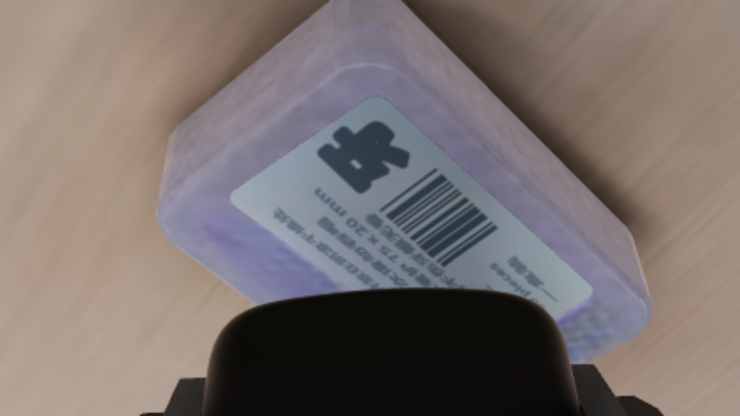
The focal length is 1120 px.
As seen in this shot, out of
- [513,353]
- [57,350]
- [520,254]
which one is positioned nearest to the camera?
[513,353]

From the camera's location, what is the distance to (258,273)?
203 millimetres

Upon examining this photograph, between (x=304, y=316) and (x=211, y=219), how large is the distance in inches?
2.16

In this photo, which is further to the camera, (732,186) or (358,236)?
(732,186)

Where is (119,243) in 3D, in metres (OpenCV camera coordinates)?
(-0.051, 0.007, 0.229)

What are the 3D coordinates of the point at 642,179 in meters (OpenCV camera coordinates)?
(0.054, -0.006, 0.221)

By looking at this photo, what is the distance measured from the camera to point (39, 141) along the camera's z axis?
0.692 feet

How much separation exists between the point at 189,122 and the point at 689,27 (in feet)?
0.298

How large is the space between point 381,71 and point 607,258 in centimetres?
6.0

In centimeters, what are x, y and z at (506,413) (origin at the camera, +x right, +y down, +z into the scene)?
(1.6, 2.4, 13.1)

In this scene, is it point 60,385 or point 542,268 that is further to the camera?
point 60,385

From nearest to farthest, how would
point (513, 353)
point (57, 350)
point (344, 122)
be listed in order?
1. point (513, 353)
2. point (344, 122)
3. point (57, 350)

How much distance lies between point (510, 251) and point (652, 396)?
0.085 m

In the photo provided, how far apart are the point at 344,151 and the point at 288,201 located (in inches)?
0.57

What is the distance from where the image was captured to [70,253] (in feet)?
0.755

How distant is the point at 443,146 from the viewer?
0.185 meters

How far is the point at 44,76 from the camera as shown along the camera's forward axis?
0.660 ft

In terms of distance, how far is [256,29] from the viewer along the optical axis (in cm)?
19.6

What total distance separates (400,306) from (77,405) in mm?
143

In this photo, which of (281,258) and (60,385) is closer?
(281,258)

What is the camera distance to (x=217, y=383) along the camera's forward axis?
139 mm

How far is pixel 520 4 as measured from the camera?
0.194m

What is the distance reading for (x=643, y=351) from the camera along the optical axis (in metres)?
0.255
